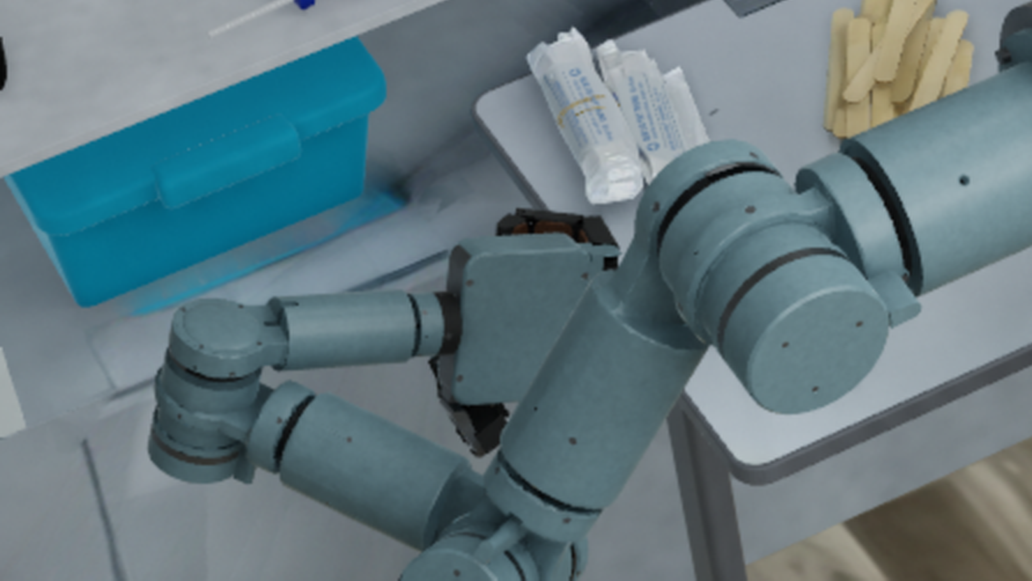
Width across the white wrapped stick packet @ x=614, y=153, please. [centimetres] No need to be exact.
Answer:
5 cm
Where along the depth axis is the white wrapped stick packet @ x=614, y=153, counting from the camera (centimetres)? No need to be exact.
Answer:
321 cm
